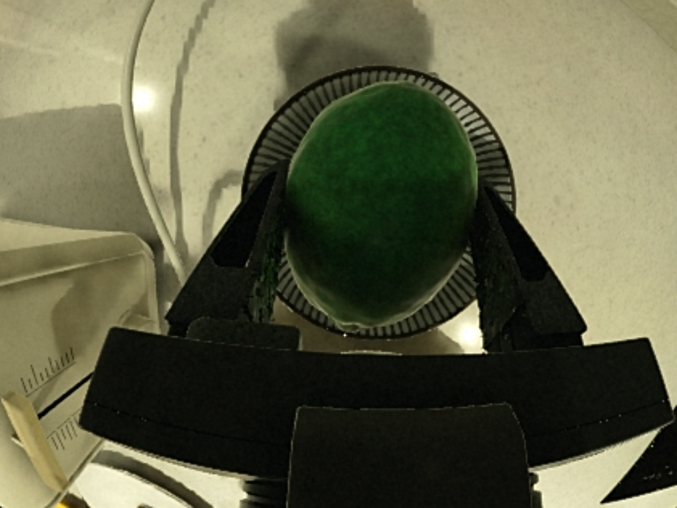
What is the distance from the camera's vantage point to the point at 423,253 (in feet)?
0.281

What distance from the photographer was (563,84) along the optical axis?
0.541 ft

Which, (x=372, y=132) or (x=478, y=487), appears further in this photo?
(x=372, y=132)

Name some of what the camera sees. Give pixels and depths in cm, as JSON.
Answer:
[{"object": "green fruit", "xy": [396, 204], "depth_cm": 8.0}]

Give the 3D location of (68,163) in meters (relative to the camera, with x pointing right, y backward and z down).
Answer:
(-0.199, -0.187, -0.064)

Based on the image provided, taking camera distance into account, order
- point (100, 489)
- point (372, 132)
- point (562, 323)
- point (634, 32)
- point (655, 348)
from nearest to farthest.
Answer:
point (562, 323)
point (372, 132)
point (634, 32)
point (655, 348)
point (100, 489)

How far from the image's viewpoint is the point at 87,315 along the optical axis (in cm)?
12.9

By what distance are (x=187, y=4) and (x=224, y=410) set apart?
0.231 metres

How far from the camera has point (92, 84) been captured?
173mm

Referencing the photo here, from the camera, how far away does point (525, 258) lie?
0.084 m

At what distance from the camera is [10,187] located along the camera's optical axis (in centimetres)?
19.2

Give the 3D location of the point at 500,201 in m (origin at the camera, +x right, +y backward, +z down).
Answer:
(0.050, -0.095, -0.016)

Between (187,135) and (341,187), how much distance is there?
0.476ft

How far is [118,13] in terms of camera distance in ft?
0.525

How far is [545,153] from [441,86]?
0.351 feet

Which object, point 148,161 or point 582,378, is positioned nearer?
point 582,378

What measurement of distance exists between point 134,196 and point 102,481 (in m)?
0.340

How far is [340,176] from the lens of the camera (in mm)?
84
